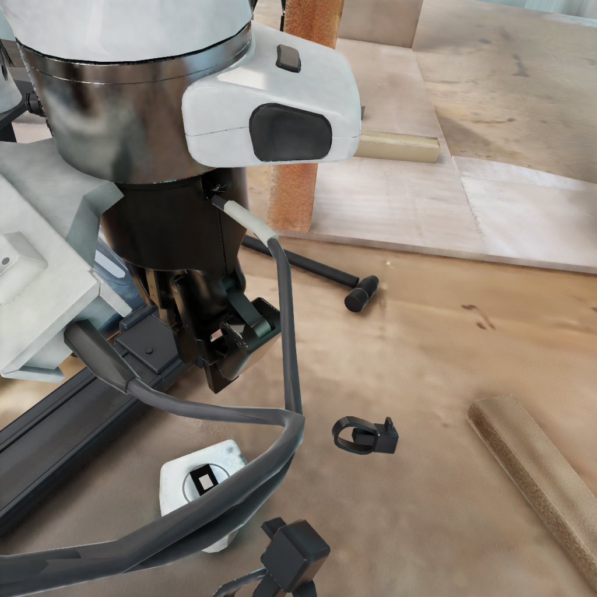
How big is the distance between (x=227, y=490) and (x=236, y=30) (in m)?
0.16

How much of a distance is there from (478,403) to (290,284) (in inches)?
13.22

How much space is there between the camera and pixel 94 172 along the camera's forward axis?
197 millimetres

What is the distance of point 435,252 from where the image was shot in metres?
0.65

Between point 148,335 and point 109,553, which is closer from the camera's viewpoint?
point 109,553

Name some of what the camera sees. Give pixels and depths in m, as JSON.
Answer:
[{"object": "thin wooden strip", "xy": [527, 456], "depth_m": 0.418}, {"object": "black hammer", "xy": [364, 291], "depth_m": 0.554}, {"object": "wooden block", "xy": [395, 151], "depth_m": 0.802}]

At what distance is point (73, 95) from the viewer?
0.17 metres

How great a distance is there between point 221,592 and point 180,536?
16 millimetres

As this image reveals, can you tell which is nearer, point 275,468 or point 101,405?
point 275,468

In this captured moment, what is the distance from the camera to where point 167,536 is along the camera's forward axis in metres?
0.07

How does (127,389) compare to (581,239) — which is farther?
(581,239)

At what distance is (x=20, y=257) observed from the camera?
0.16 metres

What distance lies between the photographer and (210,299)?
0.856ft

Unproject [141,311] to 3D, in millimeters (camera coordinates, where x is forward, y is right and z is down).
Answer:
(464, -142, 12)

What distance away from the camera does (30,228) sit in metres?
0.17

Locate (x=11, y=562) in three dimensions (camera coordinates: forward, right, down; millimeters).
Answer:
(61, -34, 31)

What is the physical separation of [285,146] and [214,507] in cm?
14.9

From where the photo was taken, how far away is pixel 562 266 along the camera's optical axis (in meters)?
0.66
